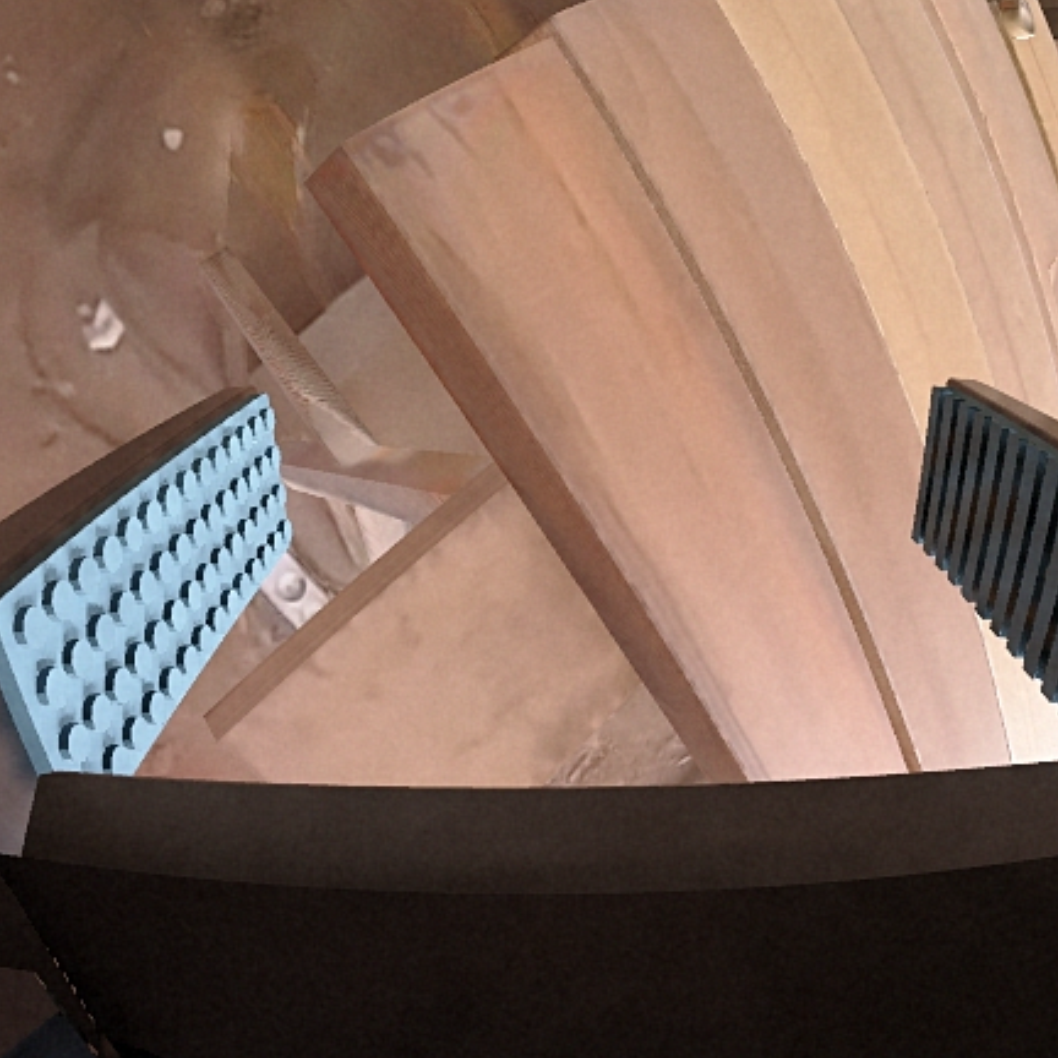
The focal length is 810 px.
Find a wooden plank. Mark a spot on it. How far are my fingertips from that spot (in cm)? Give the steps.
Where the fingertips would meet: pixel (602, 428), depth ≈ 11.4 cm
Wooden plank: pixel (723, 554), depth ≈ 34.6 cm
Ahead = object depth - fingertip depth = 34.6 - 11.4 = 23.2 cm
Right of the fingertips ≈ 6.7 cm
Down from the fingertips ≈ -0.1 cm
Total distance = sqrt(ahead^2 + right^2 + down^2) = sqrt(23.2^2 + 6.7^2 + (-0.1)^2) = 24.1 cm
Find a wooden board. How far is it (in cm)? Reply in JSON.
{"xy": [383, 682], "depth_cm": 32.0}
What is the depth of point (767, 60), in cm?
31.0
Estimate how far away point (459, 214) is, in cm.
25.1
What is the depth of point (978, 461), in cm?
8.4
